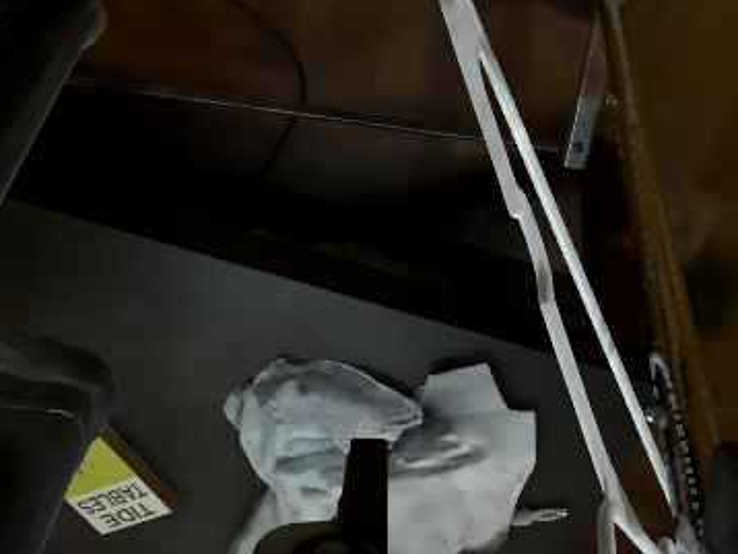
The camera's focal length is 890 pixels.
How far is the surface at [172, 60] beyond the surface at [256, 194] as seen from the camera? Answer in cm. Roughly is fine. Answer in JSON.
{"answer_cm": 17}

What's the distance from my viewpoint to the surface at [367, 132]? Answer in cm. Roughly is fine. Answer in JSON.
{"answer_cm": 114}

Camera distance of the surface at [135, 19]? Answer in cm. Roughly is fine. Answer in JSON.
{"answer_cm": 110}

